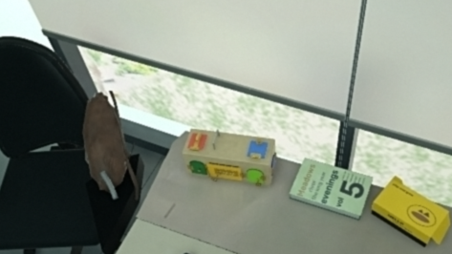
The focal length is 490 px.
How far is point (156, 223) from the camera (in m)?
1.695
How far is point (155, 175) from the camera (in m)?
2.801
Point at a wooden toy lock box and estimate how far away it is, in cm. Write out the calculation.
Position in the image: (257, 165)
Edges: (183, 149), (275, 165)
Span in pixels = √((275 - 183)² + (165 - 149)²) = 93 px
Physical span ≈ 32.1 cm
Distance from the camera = focal length · physical span / span in pixels = 490 · 32.1 / 93 = 169.1 cm
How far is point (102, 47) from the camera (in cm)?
222.1
